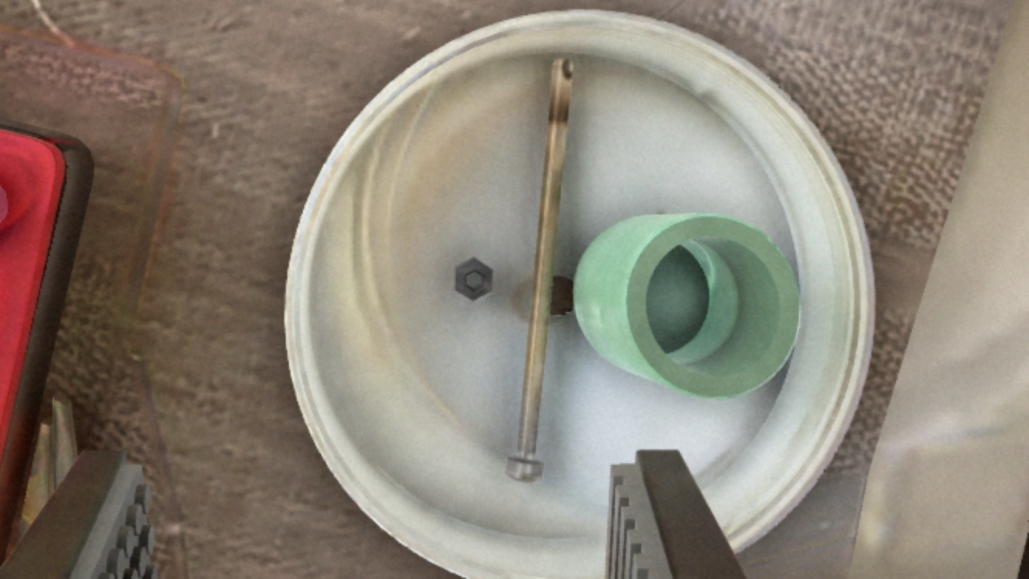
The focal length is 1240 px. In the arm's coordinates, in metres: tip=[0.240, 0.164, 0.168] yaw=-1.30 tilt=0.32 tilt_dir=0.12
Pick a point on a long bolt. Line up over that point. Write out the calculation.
Long bolt: pixel (550, 189)
Spot straight below the gripper: (379, 415)
Offset right in the picture ~ 0.030 m
Offset up in the picture ~ 0.040 m
Picture right, in the arm's axes = (cos(yaw), sin(yaw)) = (cos(-1.30), sin(-1.30)) = (0.267, -0.964)
Picture up, in the arm's axes = (-sin(yaw), cos(yaw)) = (0.964, 0.267)
Move = offset right * picture right + offset up * picture up = 0.030 * (0.267, -0.964) + 0.040 * (0.964, 0.267) = (0.047, -0.018) m
Target = tip + move = (0.240, 0.164) + (0.047, -0.018) = (0.287, 0.146) m
Length of the move = sqrt(0.047**2 + (-0.018)**2) = 0.050 m
Lined up to begin with (within 0.02 m)? 0.050 >= 0.02, so no
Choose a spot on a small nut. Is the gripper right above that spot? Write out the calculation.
Small nut: pixel (475, 266)
Spot straight below the gripper: (379, 415)
Offset right in the picture ~ 0.016 m
Offset up in the picture ~ 0.027 m
Picture right, in the arm's axes = (cos(yaw), sin(yaw)) = (cos(-1.30), sin(-1.30)) = (0.267, -0.964)
Picture up, in the arm's axes = (-sin(yaw), cos(yaw)) = (0.964, 0.267)
Move = offset right * picture right + offset up * picture up = 0.016 * (0.267, -0.964) + 0.027 * (0.964, 0.267) = (0.030, -0.008) m
Target = tip + move = (0.240, 0.164) + (0.030, -0.008) = (0.270, 0.156) m
Length of the move = sqrt(0.030**2 + (-0.008)**2) = 0.031 m
Lined up (within 0.02 m)? 0.031 >= 0.02, so no
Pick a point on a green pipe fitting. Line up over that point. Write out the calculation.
Green pipe fitting: pixel (747, 318)
Spot straight below the gripper: (379, 415)
Offset right in the picture ~ 0.059 m
Offset up in the picture ~ 0.019 m
Picture right, in the arm's axes = (cos(yaw), sin(yaw)) = (cos(-1.30), sin(-1.30)) = (0.267, -0.964)
Picture up, in the arm's axes = (-sin(yaw), cos(yaw)) = (0.964, 0.267)
Move = offset right * picture right + offset up * picture up = 0.059 * (0.267, -0.964) + 0.019 * (0.964, 0.267) = (0.034, -0.052) m
Target = tip + move = (0.240, 0.164) + (0.034, -0.052) = (0.274, 0.112) m
Length of the move = sqrt(0.034**2 + (-0.052)**2) = 0.062 m
Lined up to begin with (within 0.02 m)? 0.062 >= 0.02, so no
